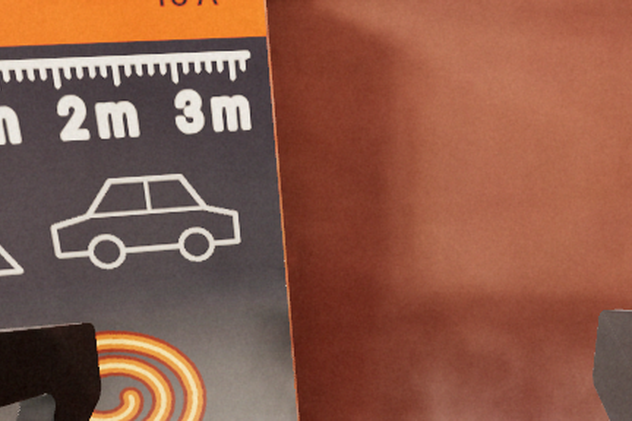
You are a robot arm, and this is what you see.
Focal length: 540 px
<question>If the jaws kept going straight ahead, would they pass within 2 cm of the spot at x=253, y=157?</question>
<answer>no</answer>
<question>distance gripper fingertips→the spot at x=144, y=405?</question>
<answer>It measures 7 cm.</answer>
<question>Estimate how much forward motion is left before the fingertips draw even with the spot at x=253, y=157.</question>
<answer>4 cm ahead.</answer>
<question>fingertips to the spot at x=180, y=108, forward component along the approach axis only?</question>
<answer>The spot at x=180, y=108 is 4 cm ahead.</answer>
<question>Where is the spot at x=180, y=108 left-right relative to the gripper fingers, and how far?</question>
<answer>Just about 4 cm left.</answer>
<question>In the picture from the camera on the wrist, what's the up/down difference between the spot at x=180, y=108 and the gripper's direction line?</question>
<answer>About 4 cm up.</answer>
